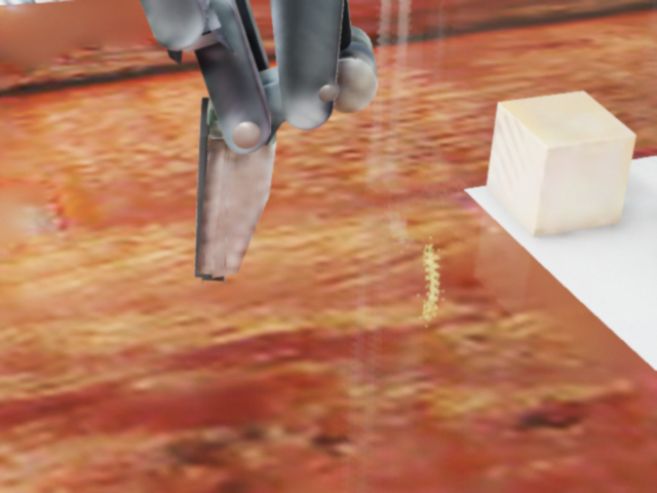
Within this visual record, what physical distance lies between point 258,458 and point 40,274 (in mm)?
96

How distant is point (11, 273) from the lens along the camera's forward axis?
0.45 m

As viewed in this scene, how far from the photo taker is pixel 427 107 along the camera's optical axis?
55.8 centimetres

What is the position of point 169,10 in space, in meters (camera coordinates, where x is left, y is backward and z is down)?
(0.029, -0.310, -0.043)

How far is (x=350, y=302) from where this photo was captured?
17.86 inches

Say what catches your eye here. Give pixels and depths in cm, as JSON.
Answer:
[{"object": "wooden block", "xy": [540, 161], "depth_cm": 47.8}]

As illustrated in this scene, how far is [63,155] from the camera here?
51.2cm

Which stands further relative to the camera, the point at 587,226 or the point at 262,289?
the point at 587,226

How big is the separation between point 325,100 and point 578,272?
0.536ft

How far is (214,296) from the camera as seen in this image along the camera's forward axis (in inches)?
17.78

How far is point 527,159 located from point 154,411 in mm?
142

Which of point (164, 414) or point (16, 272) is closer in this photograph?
point (164, 414)

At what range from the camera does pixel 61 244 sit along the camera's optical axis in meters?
0.47

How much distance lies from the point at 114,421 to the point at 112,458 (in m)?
0.01

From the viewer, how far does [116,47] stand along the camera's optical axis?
57.9 centimetres

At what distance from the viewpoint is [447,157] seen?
1.735 feet

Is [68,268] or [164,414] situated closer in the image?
[164,414]

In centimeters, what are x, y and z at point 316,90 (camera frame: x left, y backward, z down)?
(0.2, -33.1, -3.1)
